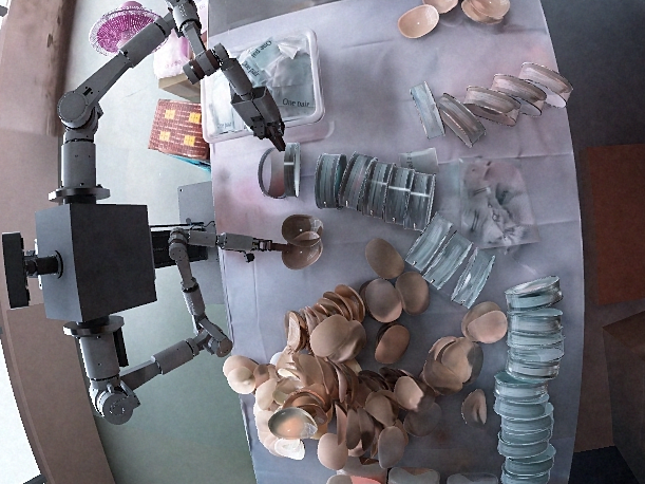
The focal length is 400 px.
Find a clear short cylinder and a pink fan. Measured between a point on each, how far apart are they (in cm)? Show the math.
Clear short cylinder: at (421, 207), depth ≈ 102.3 cm
Pink fan: at (114, 32), depth ≈ 128.0 cm
Gap in the image plane ≈ 133.6 cm
Depth gap = 128.0 − 102.3 = 25.7 cm
Distance = √(gap in the image plane² + depth gap²) = √(133.6² + 25.7²) = 136.0 cm
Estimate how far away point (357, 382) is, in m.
1.055
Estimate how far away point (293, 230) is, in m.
1.196
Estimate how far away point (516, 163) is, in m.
1.051
